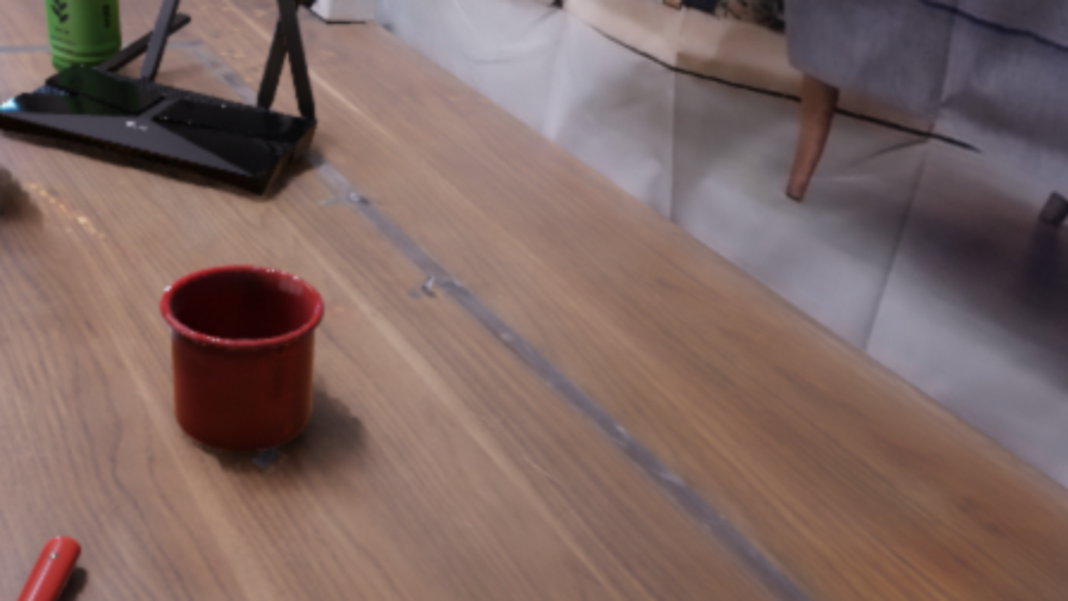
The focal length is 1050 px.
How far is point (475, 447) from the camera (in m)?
0.65
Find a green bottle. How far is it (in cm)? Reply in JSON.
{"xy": [96, 25], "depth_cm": 105.2}
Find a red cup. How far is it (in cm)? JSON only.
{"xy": [232, 380], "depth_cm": 58.6}
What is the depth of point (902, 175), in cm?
79.0
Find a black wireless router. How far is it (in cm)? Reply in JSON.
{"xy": [210, 141], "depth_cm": 92.6}
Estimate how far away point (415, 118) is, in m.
1.13
